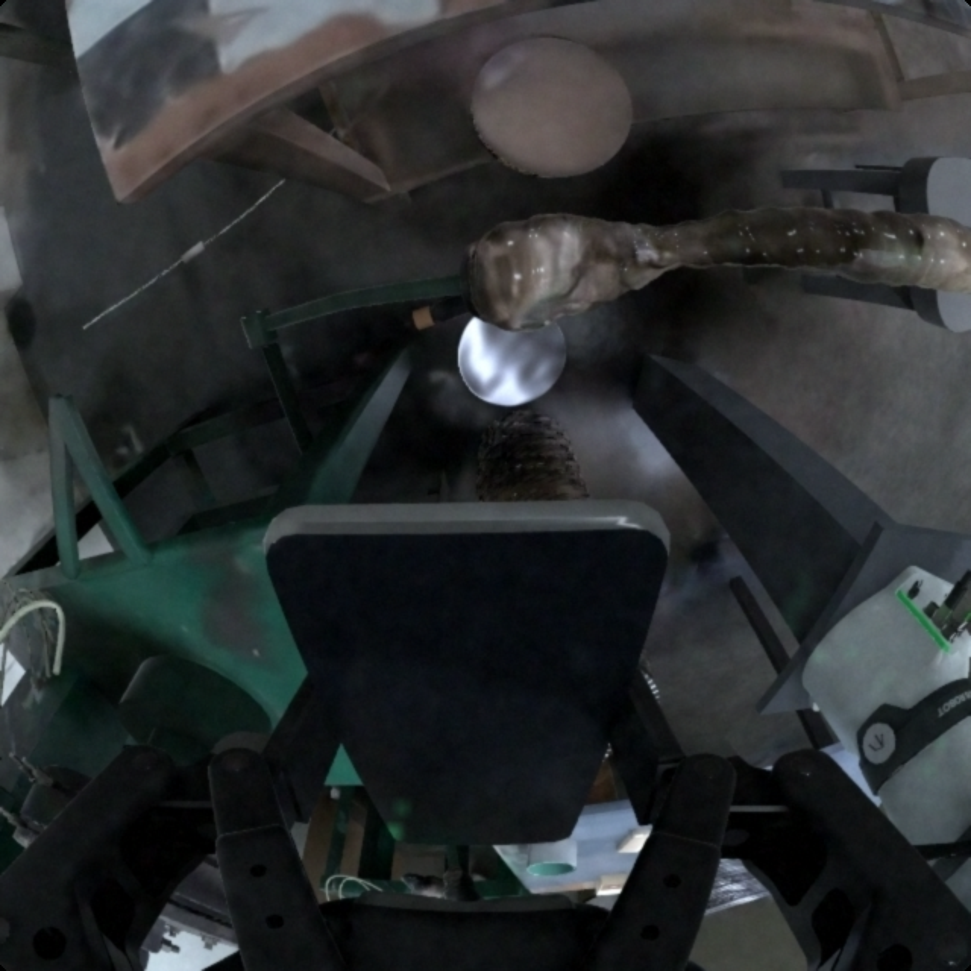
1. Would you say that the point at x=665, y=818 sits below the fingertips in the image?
yes
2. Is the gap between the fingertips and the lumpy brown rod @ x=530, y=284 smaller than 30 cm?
no
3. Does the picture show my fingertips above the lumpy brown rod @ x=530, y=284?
no
